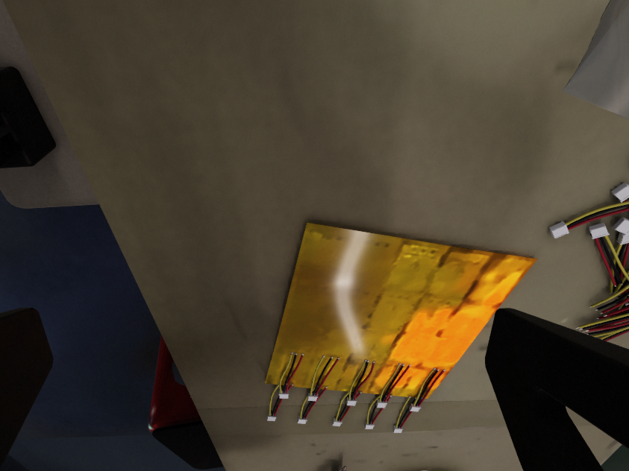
[INFO] depth at the yellow rectangular panel @ (353, 282): 197 millimetres
[INFO] range to point (98, 258): 1191 millimetres
[INFO] point (432, 160) distance to camera: 156 millimetres
